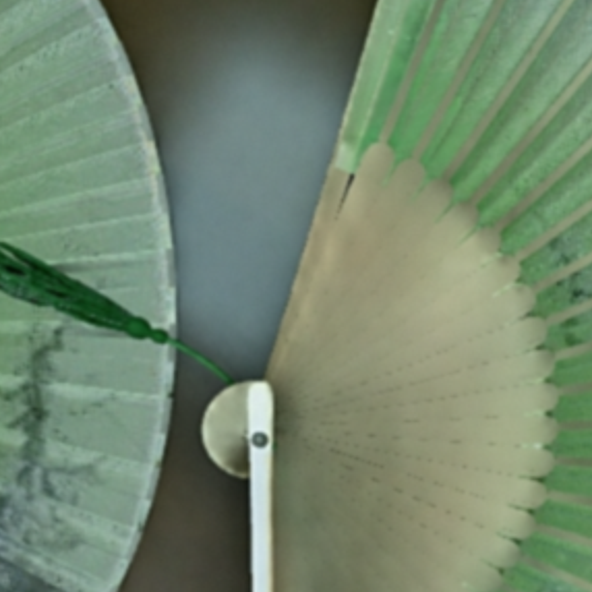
Give the depth of the green folding fan at (396, 419) relative to the camera. [mm] Answer in a sentence. Answer: The camera is separated from the green folding fan at (396, 419) by 178mm.
From this vantage point, how far off is pixel (415, 249) in mm? Answer in a sentence. Answer: In camera coordinates, pixel (415, 249) has a depth of 181mm.
I'd like the distance from the camera to pixel (441, 375). [mm] Answer in a sentence. Answer: The camera is separated from pixel (441, 375) by 180mm.
How far into the scene is pixel (210, 65), counting from the camera in mm? Answer in a sentence. Answer: Along the camera's viewing axis, pixel (210, 65) is 188mm out.
the depth at pixel (481, 460) in mm? Answer in a sentence. Answer: The depth of pixel (481, 460) is 179mm.
